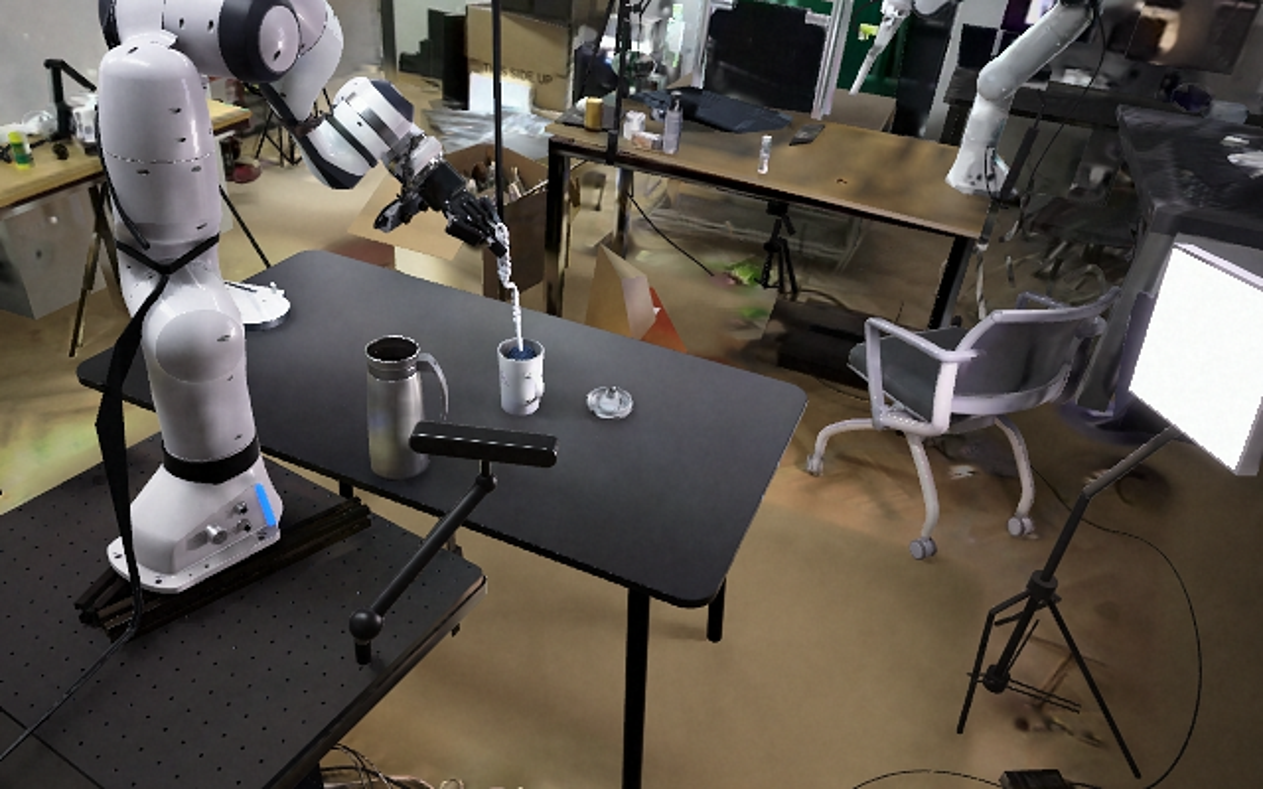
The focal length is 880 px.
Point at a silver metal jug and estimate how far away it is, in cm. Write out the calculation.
Location: (403, 391)
Edges: (405, 337), (409, 479)
Size in pixels = √((409 − 405)² + (479 − 337)²) = 142 px
True size ≈ 24.1 cm
Depth = focal length × true size ÷ size in pixels = 880 × 24.1 ÷ 142 = 149.4 cm
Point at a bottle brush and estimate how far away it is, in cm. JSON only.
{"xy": [527, 354], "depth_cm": 162.8}
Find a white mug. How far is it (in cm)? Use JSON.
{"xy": [514, 401], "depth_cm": 164.8}
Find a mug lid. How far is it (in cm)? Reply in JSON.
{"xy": [614, 397], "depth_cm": 172.3}
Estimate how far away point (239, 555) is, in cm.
117.0
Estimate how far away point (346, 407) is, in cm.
164.0
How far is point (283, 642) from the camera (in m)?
1.130
